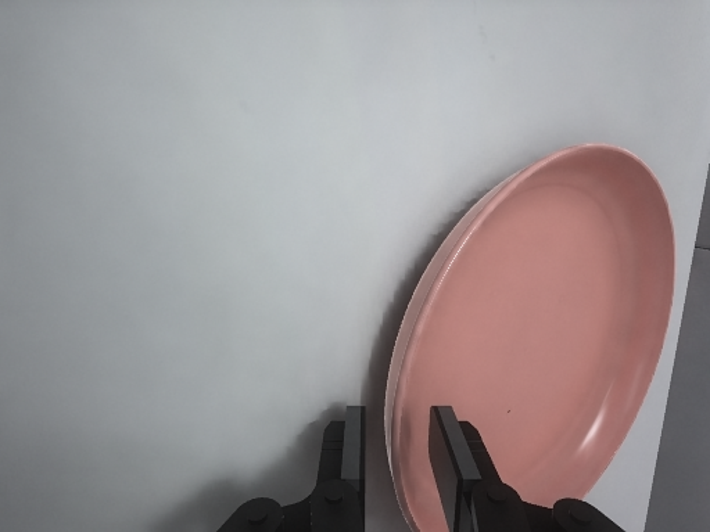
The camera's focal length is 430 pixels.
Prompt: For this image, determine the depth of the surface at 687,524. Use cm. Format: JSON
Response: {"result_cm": 42.2}

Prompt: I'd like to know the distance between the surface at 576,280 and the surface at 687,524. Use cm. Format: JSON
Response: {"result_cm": 37.8}

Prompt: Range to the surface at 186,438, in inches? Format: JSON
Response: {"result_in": 5.3}

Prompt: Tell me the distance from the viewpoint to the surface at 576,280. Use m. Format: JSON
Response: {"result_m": 0.227}

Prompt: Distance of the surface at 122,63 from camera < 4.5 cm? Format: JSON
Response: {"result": false}

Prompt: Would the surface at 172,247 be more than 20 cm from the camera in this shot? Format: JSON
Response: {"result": false}

